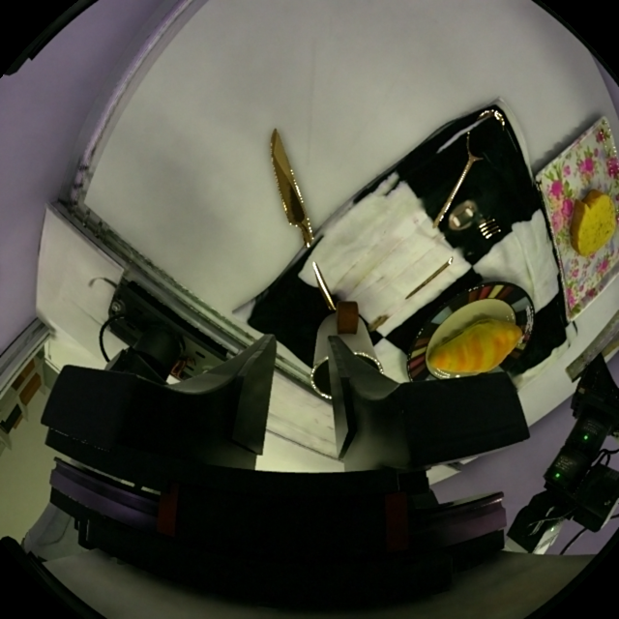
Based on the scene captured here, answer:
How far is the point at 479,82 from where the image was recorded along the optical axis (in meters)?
0.17

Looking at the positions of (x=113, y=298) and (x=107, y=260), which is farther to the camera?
(x=113, y=298)

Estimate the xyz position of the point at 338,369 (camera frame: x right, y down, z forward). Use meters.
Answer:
(0.010, 0.022, 0.094)

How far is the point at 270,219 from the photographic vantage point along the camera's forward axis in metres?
0.28

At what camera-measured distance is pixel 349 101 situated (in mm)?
203

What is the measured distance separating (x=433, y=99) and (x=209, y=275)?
33.0 cm

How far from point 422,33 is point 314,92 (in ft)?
0.46

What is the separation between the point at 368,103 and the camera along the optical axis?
0.20m

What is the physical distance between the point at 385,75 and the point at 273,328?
32.3cm

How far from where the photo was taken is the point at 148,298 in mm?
331

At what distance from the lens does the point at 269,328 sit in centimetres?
33.9

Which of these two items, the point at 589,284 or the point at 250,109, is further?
the point at 589,284

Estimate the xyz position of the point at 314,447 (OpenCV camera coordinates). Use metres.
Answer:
(0.012, 0.303, 0.531)

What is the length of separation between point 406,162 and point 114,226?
361 millimetres

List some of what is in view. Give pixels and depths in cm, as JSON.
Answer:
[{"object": "metal utensil", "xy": [453, 192], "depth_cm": 23.8}, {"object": "yellow bread slice", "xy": [595, 234], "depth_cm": 21.6}, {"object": "yellow croissant", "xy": [477, 355], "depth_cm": 30.6}, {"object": "copper knife", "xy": [289, 183], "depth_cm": 24.8}]

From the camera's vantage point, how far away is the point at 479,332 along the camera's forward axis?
30.7 centimetres

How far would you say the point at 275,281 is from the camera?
31.2 cm

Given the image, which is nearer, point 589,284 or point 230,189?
point 230,189
